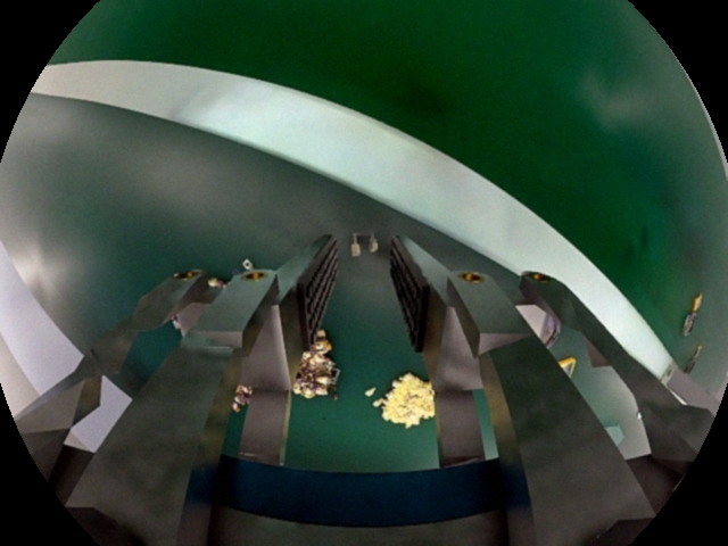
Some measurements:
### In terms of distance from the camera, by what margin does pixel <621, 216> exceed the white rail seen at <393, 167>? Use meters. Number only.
0.022

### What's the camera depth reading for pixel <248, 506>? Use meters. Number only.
0.013

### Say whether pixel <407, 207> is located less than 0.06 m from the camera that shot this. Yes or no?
no

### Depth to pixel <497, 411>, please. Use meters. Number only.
0.020

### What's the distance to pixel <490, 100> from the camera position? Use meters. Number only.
0.138

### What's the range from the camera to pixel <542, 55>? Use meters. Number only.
0.122

